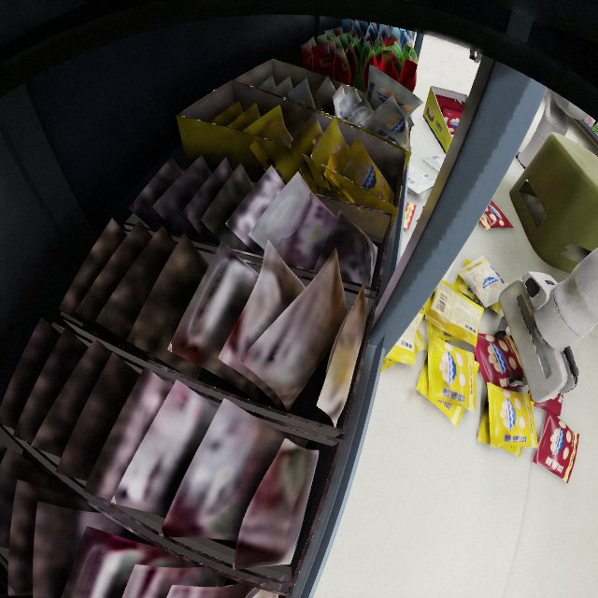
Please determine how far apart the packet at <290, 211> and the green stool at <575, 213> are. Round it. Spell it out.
sixty-nine centimetres
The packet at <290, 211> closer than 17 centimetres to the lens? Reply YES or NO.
NO
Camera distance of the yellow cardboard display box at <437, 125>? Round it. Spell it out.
eighty-nine centimetres
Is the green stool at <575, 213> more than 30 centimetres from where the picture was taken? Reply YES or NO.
YES
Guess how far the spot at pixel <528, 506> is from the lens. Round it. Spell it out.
thirty-three centimetres
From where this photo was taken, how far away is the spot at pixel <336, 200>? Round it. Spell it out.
thirty-five centimetres
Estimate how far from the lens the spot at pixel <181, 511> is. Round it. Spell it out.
sixteen centimetres
